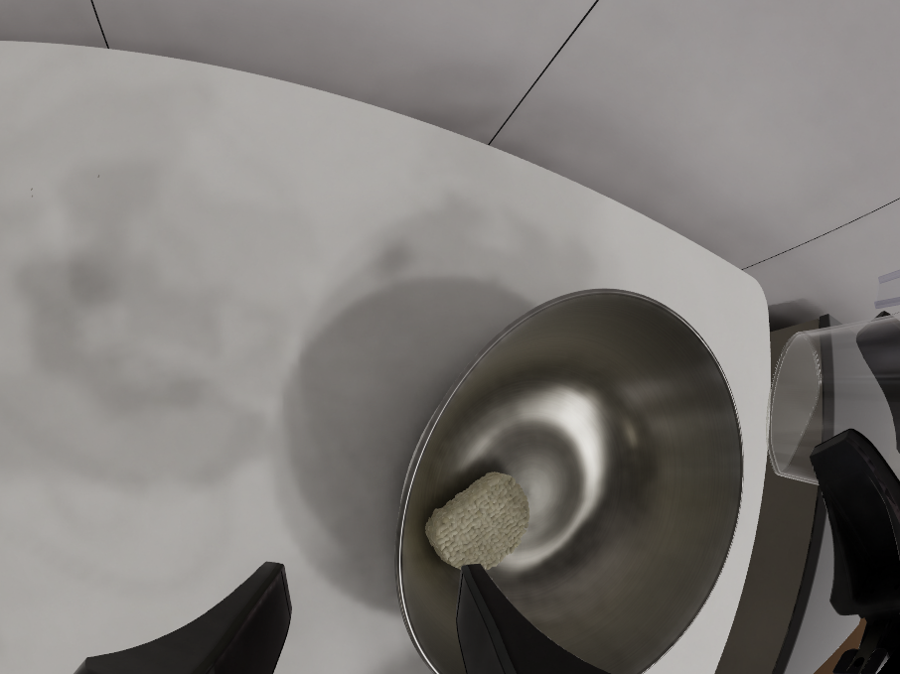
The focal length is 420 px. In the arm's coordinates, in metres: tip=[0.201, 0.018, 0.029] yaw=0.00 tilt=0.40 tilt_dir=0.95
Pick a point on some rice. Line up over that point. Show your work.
Rice: at (499, 523)
Spot straight below the gripper: (332, 501)
Error right in the picture ≈ 0.091 m
Error up in the picture ≈ -0.015 m
Picture right, in the arm's axes = (cos(yaw), sin(yaw)) = (cos(0.00), sin(0.00)) = (1.000, 0.000)
Picture up, in the arm's axes = (-sin(yaw), cos(yaw)) = (0.000, 1.000)
Move = error right × picture right + error up × picture up = 0.091 × (1.000, 0.000) + (-0.015) × (0.000, 1.000) = (0.091, -0.015) m
Goal = tip + move = (0.201, 0.018) + (0.091, -0.015) = (0.292, 0.003) m
Distance to move = √(0.091² + (-0.015)²) = 0.092 m
Already lined up (within 0.02 m)? 0.092 ≥ 0.02, so no
